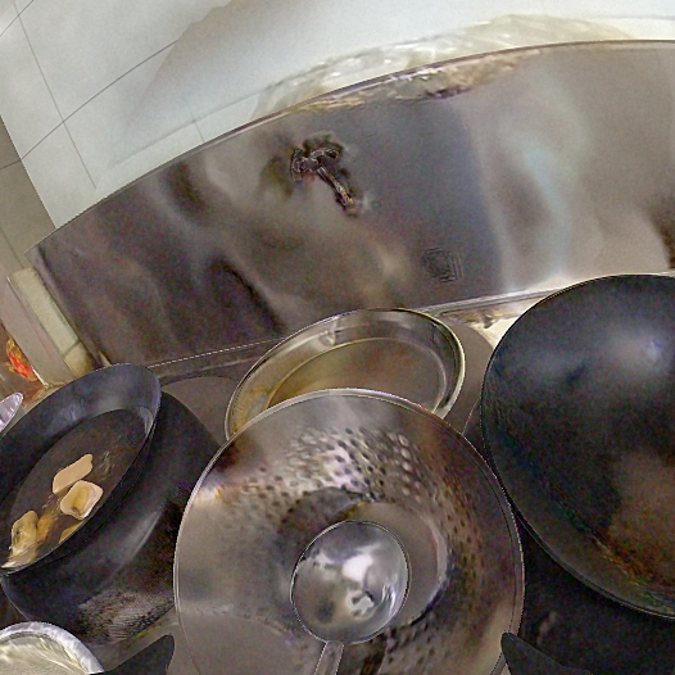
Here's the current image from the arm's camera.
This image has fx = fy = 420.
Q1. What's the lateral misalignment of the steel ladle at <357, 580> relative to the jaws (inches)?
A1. 1.0 inches to the right

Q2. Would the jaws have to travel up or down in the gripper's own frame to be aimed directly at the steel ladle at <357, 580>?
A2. down

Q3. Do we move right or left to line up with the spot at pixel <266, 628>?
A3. left

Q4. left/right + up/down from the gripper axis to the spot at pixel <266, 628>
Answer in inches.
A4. 2.4 inches to the left, then 6.5 inches down

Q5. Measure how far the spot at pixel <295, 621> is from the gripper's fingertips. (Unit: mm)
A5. roughly 283 millimeters

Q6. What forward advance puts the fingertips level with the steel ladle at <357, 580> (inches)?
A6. roughly 9.7 inches

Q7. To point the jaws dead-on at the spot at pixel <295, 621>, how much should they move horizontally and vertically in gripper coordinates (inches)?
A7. 1.4 inches to the left, then 6.5 inches down

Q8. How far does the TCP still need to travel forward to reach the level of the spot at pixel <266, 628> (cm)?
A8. roughly 21.7 centimeters

